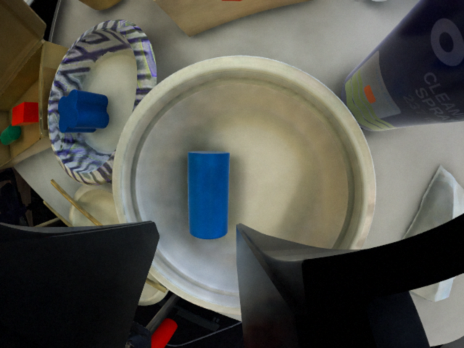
Query: What is the fingertip distance to the chopstick at (84, 213)?
Result: 16.3 centimetres
Query: How far does the green block at (11, 135) sit from the gripper fingertips?
Result: 37.8 centimetres
Query: Relative to where the hand is now, is the red block at (25, 117) left or right?
Result: left
Query: What is the projected distance from the fingertips to the blue block at (214, 220) along the approach direction?
Result: 3.2 centimetres
Query: How far must the fingertips go to be at the spot at pixel (338, 1)?
Result: 20.7 centimetres
Query: What's the lateral misalignment of the blue block at (214, 220) relative to the jaws?
Result: 0.6 centimetres right
Query: The spot at pixel (127, 109): nearer than 20 centimetres to the end effector's fingertips?
Result: yes
Query: which way to nudge the arm for the spot at pixel (397, 106), left or right
Result: right
